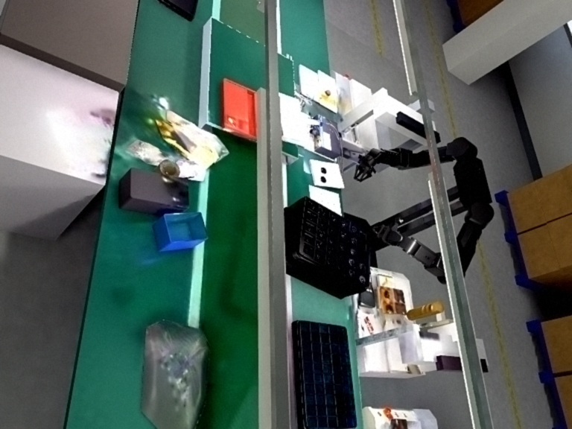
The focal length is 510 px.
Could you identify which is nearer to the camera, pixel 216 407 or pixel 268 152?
pixel 268 152

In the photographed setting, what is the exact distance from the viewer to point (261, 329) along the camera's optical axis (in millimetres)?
1311

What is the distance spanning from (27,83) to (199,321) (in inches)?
46.24

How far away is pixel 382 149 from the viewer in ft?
9.32

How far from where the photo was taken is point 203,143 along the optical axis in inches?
96.42

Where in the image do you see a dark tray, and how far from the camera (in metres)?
(338, 407), 2.335 metres

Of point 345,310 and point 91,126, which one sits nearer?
point 91,126

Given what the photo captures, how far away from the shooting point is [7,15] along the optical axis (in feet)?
6.61

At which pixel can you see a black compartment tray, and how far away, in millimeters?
[362, 239], 2662 millimeters

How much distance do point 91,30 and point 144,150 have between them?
1.926 feet

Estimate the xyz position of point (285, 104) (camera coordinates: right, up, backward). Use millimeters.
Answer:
(-2, 608, -2815)

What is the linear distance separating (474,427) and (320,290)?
104.5cm

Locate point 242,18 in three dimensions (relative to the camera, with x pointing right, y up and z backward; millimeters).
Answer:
(-262, 1181, -3059)

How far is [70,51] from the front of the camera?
2134 mm

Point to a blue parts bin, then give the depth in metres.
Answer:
(192, 235), 2.221 metres

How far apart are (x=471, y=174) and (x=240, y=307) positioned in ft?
4.38

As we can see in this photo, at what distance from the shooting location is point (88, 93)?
2.17 metres

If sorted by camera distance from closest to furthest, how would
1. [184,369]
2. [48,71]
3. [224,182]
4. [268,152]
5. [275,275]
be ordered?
[275,275] < [268,152] < [184,369] < [48,71] < [224,182]

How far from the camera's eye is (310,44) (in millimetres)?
3416

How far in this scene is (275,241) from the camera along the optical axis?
1.42 m
